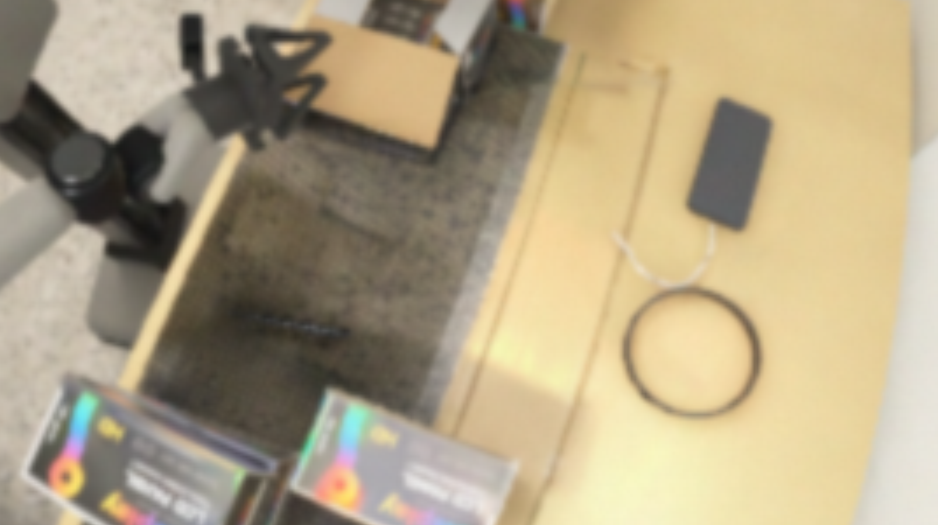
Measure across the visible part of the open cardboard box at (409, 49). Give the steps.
Real span ~ 18.5 cm
Edges: (311, 16), (471, 70)
Span in pixels = sqrt((471 - 311)**2 + (70 - 16)**2) = 169 px
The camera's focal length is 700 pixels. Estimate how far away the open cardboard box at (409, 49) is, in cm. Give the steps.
Distance from the camera = focal length * real span / span in pixels = 700 * 18.5 / 169 = 76.6 cm
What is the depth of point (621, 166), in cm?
76.9
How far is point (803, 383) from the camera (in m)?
0.638
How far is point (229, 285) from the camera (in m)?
0.745
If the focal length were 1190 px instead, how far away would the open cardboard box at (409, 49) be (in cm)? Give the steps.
Distance from the camera = focal length * real span / span in pixels = 1190 * 18.5 / 169 = 130.3 cm
